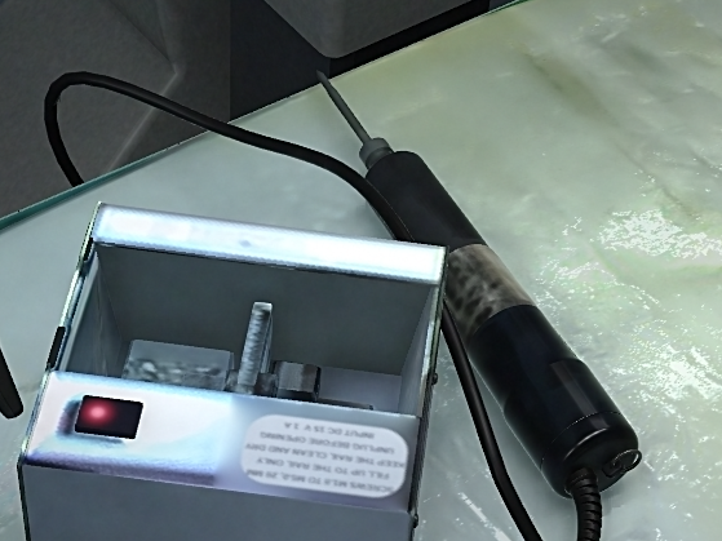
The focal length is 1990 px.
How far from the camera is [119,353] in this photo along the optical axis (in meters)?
0.726

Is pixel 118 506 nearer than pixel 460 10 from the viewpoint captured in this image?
Yes

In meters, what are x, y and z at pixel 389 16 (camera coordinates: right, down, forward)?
(0.016, -0.144, 1.137)

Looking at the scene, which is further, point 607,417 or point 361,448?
point 607,417

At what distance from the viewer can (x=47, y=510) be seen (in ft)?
2.111

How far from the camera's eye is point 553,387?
796 millimetres

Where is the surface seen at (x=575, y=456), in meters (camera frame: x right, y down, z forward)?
(0.085, 0.073, 0.779)

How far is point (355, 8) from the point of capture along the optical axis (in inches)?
43.87

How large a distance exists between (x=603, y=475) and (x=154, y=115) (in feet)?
2.210

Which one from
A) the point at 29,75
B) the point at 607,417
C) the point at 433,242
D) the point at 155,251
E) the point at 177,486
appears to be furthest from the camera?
the point at 29,75

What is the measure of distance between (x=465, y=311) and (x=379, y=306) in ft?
0.462

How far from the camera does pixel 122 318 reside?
72.2cm

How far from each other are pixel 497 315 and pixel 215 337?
15.1 centimetres

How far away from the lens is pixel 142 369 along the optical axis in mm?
707

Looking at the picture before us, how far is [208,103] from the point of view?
141.9cm

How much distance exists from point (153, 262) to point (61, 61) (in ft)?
2.525

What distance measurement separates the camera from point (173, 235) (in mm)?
700
